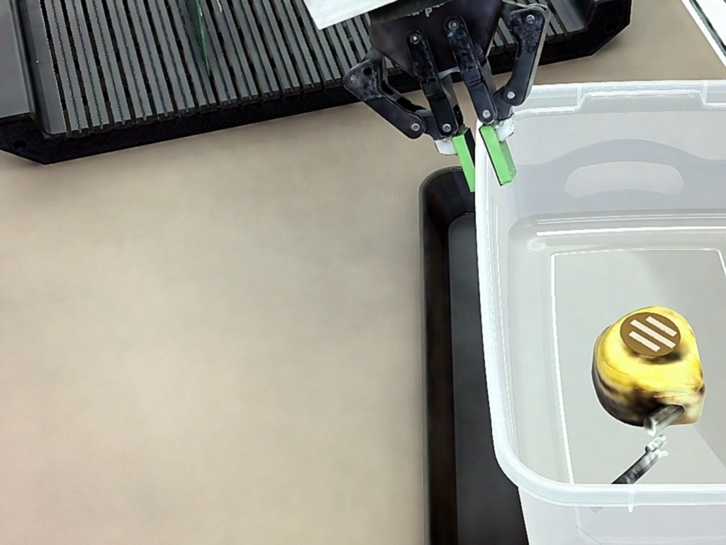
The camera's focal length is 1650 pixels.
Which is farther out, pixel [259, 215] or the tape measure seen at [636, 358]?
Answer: Pixel [259, 215]
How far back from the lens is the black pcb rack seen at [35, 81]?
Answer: 122.6 centimetres
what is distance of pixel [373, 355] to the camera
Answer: 106.3 centimetres
